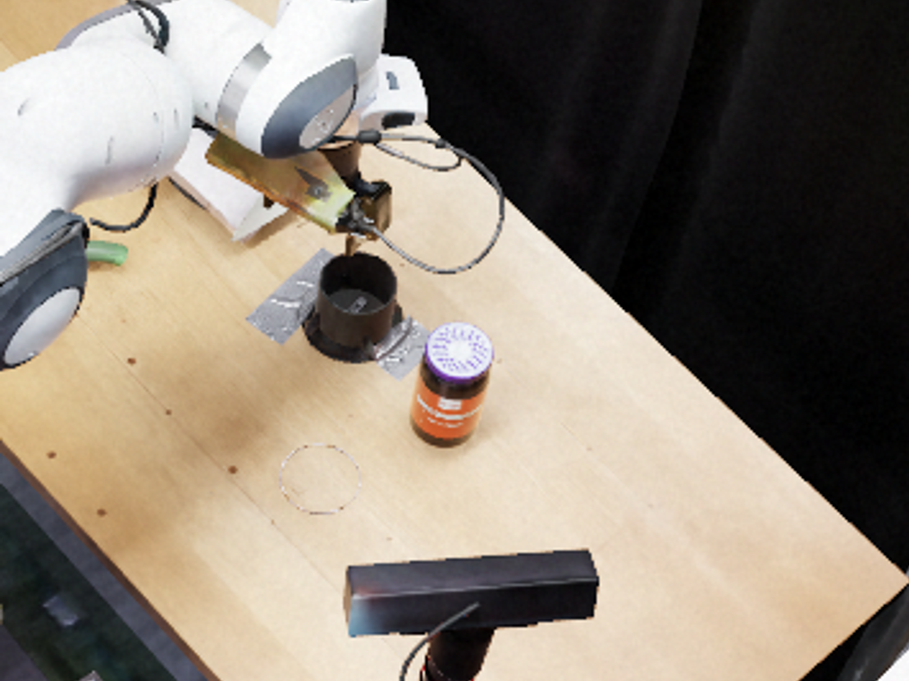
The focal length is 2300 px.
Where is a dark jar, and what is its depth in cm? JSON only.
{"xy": [454, 408], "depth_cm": 223.3}
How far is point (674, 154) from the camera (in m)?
2.852
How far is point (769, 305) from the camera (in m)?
2.722
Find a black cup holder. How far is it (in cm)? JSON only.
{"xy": [321, 282], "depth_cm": 230.5}
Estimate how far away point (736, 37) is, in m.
2.608
